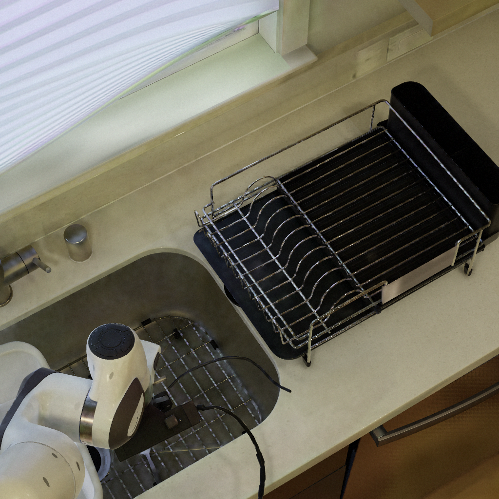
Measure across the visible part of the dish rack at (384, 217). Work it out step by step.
Real size ≈ 51.0 cm
Opposite edges: (230, 292), (482, 149)
Size in the image = √((482 - 230)² + (292 - 149)²) = 290 px
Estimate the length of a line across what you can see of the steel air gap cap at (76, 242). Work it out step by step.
Real size ≈ 4.2 cm
Opposite edges: (66, 246), (89, 239)
Size in the image = √((89 - 66)² + (246 - 239)²) = 24 px
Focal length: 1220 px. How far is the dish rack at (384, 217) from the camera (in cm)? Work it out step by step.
Depth = focal length · real size / size in the image = 1220 · 51.0 / 290 = 214.6 cm
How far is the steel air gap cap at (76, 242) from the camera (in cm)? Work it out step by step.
Depth = focal length · real size / size in the image = 1220 · 4.2 / 24 = 213.5 cm
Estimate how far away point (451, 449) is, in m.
2.595
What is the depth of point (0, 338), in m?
2.203
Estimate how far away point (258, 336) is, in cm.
214.9
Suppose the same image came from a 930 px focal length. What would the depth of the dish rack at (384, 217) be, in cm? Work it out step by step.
Depth = focal length · real size / size in the image = 930 · 51.0 / 290 = 163.6 cm
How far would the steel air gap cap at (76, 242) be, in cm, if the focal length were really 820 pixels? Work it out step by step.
Depth = focal length · real size / size in the image = 820 · 4.2 / 24 = 143.5 cm
